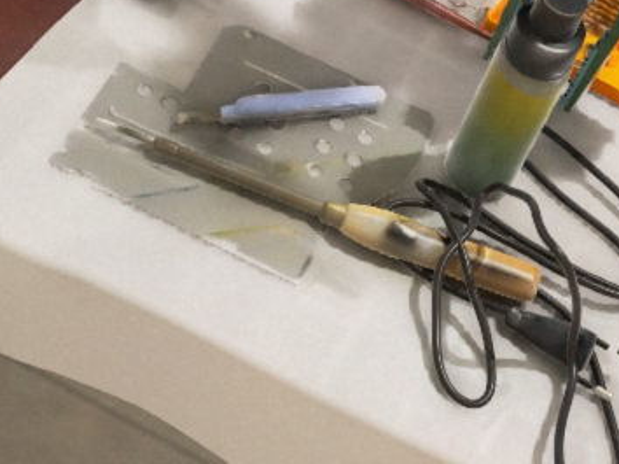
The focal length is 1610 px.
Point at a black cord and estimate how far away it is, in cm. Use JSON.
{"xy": [541, 333], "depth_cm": 79.2}
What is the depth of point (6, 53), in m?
0.881
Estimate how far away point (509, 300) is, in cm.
81.8
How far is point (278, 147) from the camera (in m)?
0.859
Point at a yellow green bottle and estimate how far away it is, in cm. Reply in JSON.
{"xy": [507, 95], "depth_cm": 79.3}
